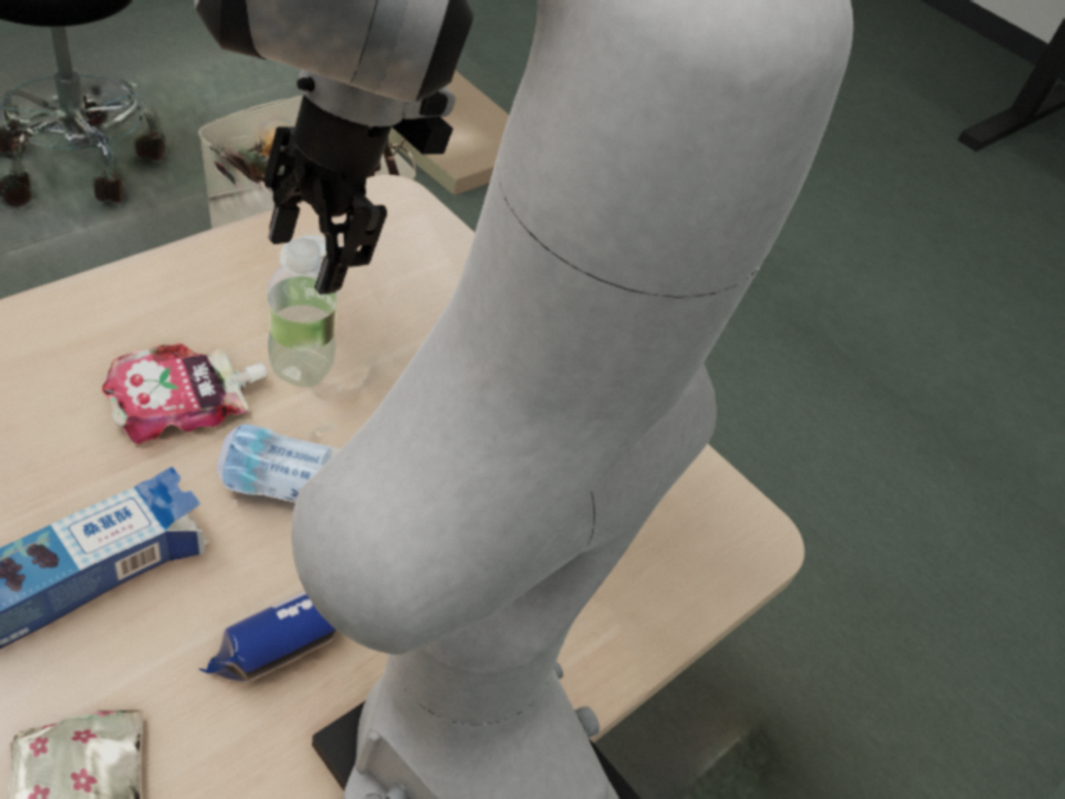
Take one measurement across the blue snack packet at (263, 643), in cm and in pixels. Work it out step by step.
True span ≈ 4.5 cm
Endpoints: (250, 616), (276, 668)
Apparent span = √((276 - 250)² + (668 - 616)²) = 58 px
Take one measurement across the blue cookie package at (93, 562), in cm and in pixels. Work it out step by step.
True span ≈ 7.0 cm
Endpoints: (71, 514), (107, 592)
Apparent span = √((107 - 71)² + (592 - 514)²) = 86 px
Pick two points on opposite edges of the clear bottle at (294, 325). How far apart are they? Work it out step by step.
True span ≈ 6.2 cm
Endpoints: (269, 325), (335, 325)
Apparent span = 335 - 269 = 66 px
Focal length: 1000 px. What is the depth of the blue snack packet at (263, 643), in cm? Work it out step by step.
Distance = focal length × true span / apparent span = 1000 × 4.5 / 58 = 77.6 cm
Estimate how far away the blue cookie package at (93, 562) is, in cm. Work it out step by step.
Distance = focal length × true span / apparent span = 1000 × 7.0 / 86 = 81.4 cm
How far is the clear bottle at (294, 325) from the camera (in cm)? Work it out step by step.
Distance = focal length × true span / apparent span = 1000 × 6.2 / 66 = 93.9 cm
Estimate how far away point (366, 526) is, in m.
0.436
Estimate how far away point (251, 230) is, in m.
1.149
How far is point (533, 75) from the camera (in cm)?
33.6
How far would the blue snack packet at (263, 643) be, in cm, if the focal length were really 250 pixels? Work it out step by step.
Distance = focal length × true span / apparent span = 250 × 4.5 / 58 = 19.4 cm
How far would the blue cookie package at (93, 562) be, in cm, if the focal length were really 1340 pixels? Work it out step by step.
Distance = focal length × true span / apparent span = 1340 × 7.0 / 86 = 109.1 cm
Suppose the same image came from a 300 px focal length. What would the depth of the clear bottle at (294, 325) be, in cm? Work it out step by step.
Distance = focal length × true span / apparent span = 300 × 6.2 / 66 = 28.2 cm
